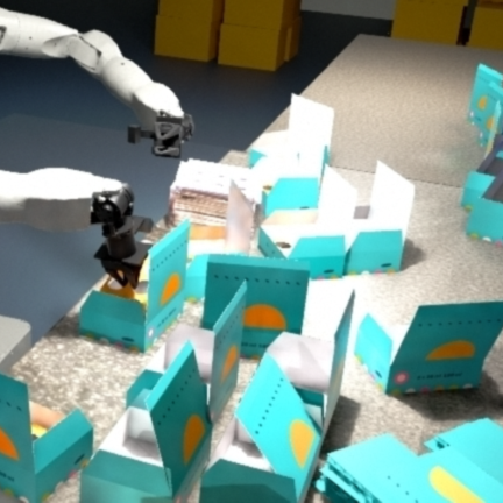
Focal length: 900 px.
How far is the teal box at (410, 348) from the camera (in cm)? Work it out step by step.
Actual size ≈ 27.0 cm
Opposite edges: (354, 353), (494, 342)
Size in the image = √((494 - 354)² + (353 - 342)²) = 140 px
Depth = focal length · actual size / size in the image = 900 · 27.0 / 140 = 173.6 cm
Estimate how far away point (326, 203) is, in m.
2.22
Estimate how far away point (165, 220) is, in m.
2.42
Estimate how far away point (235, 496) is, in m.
1.34
